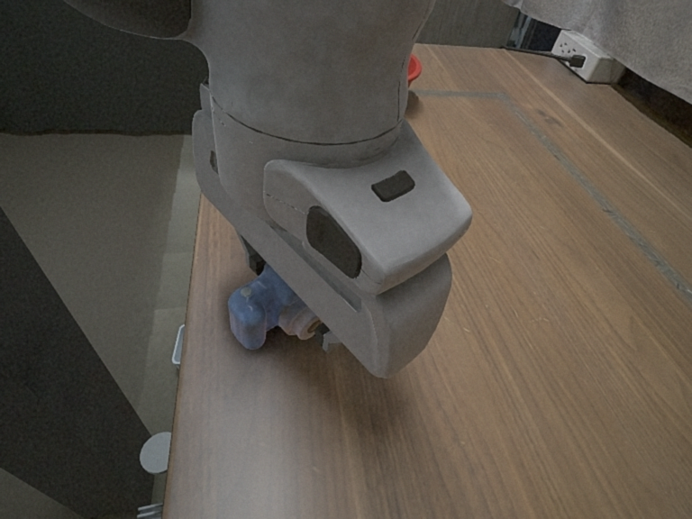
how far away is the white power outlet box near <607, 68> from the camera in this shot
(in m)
That's 0.74 metres.
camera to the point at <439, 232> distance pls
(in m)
Roughly 0.17 metres.
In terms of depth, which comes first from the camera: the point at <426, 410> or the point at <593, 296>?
The point at <426, 410>, it seems.
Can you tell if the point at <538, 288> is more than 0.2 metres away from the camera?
yes
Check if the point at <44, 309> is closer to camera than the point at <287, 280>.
no
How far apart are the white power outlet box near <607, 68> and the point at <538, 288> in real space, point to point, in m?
That's roughly 0.60 metres.
